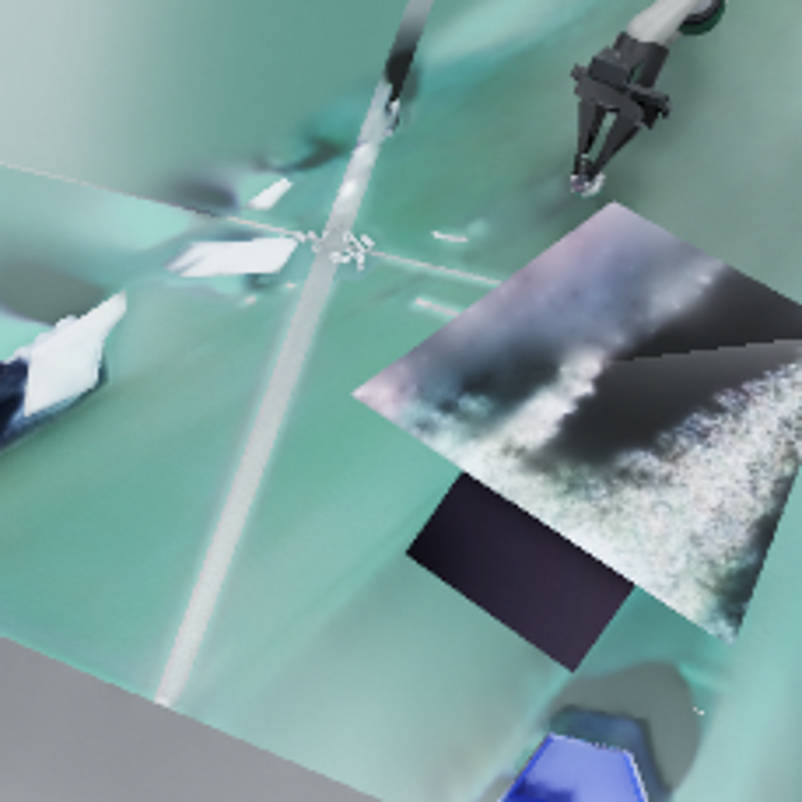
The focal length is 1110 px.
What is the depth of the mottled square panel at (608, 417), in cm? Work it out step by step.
Actual size ≈ 25.5 cm
Opposite edges: (540, 521), (715, 259)
Size in the image = √((715 − 540)² + (521 − 259)²) = 315 px
Distance from the camera = focal length × actual size ÷ size in the image = 1110 × 25.5 ÷ 315 = 89.9 cm
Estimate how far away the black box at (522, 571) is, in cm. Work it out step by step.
Actual size ≈ 16.9 cm
Opposite edges: (434, 509), (605, 630)
Size in the image = √((605 − 434)² + (630 − 509)²) = 209 px
Distance from the camera = focal length × actual size ÷ size in the image = 1110 × 16.9 ÷ 209 = 89.8 cm
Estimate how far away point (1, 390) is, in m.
1.476
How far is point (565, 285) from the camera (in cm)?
93.1
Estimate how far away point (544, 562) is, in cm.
92.1
